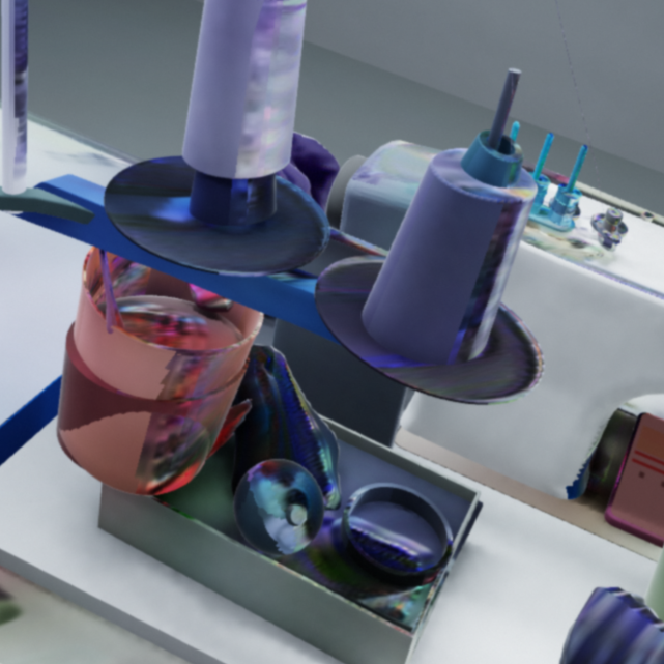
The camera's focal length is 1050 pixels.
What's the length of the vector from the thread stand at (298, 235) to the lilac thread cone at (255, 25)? around 13.7 cm
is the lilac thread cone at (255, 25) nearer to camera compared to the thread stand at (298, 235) yep
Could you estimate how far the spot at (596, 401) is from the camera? around 88.0 cm
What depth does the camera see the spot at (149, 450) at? around 73.7 cm
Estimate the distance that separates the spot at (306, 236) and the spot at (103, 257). around 14.2 cm
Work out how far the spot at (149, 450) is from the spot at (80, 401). around 5.9 cm
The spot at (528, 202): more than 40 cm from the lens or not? yep
